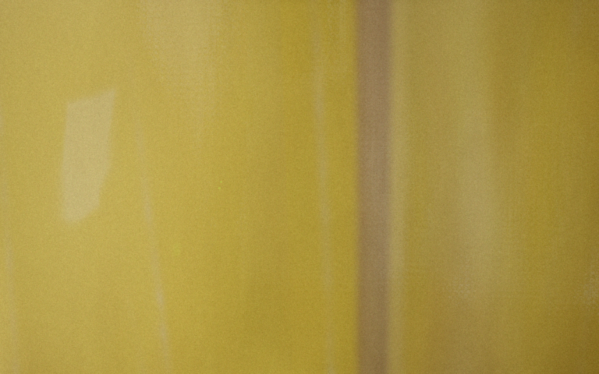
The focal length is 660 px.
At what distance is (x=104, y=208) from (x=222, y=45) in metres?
0.018

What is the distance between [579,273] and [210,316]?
34 millimetres

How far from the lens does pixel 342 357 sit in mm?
61

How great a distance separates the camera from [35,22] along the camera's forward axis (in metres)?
0.056

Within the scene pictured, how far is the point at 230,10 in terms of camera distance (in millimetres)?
52

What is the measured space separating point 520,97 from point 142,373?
1.69 inches

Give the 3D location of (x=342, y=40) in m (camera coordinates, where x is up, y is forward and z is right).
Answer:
(0.012, 0.053, 0.003)

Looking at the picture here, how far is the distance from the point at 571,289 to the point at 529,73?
0.067ft

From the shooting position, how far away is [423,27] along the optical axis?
0.175 feet

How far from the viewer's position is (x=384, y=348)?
6.1 cm

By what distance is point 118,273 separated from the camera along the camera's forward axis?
0.199 ft

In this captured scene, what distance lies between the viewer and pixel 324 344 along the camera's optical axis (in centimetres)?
6.0

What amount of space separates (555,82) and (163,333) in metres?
0.041

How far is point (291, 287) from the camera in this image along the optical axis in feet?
0.193

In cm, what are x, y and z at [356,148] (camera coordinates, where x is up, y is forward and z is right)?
(0.3, 5.5, 0.5)

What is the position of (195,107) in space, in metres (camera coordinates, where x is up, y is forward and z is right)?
(0.007, 0.055, -0.009)

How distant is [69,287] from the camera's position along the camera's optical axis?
0.062 meters
